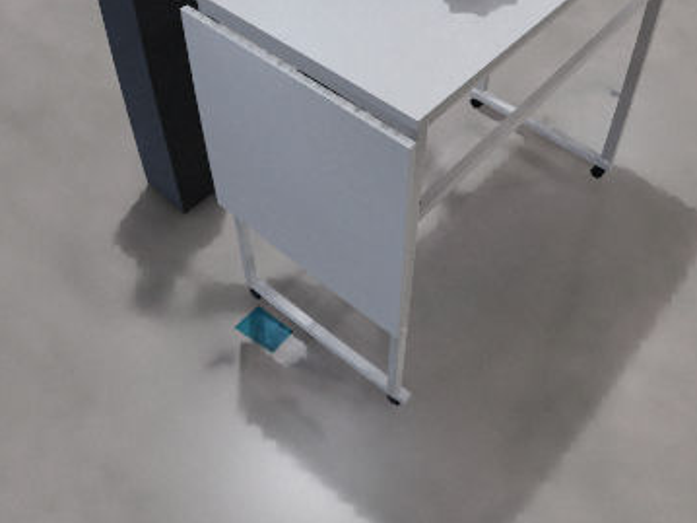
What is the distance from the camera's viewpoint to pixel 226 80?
98.7 cm

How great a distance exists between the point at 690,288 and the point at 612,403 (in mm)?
344

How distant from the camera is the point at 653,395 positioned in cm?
137.7

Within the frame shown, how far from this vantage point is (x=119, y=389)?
1414 millimetres

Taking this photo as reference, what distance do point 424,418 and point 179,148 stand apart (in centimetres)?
72.5

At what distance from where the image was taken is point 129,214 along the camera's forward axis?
5.477 feet

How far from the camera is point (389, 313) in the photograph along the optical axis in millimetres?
1082

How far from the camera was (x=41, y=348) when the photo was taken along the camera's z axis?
1.464 meters

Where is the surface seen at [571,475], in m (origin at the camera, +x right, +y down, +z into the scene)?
(0.392, 0.393, 1.294)

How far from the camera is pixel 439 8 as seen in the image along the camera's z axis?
0.897 meters

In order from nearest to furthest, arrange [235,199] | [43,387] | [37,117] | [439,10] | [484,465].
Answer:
[439,10] < [235,199] < [484,465] < [43,387] < [37,117]

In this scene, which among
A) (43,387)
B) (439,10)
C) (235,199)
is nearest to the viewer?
(439,10)

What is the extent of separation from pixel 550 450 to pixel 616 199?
650 millimetres

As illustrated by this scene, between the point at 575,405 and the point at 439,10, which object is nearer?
the point at 439,10

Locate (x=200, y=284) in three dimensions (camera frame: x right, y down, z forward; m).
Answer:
(-0.305, 0.052, 1.557)

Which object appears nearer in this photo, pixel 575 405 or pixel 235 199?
pixel 235 199

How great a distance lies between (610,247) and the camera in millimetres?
1591

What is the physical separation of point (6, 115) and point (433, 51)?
57.16 inches

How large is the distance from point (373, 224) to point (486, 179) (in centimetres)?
82.9

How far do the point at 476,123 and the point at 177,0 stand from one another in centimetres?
83.9

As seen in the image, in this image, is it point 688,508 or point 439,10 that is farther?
point 688,508

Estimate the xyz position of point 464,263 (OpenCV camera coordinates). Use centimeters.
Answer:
(24.3, 0.5, 157.9)

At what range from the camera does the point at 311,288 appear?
61.00 inches
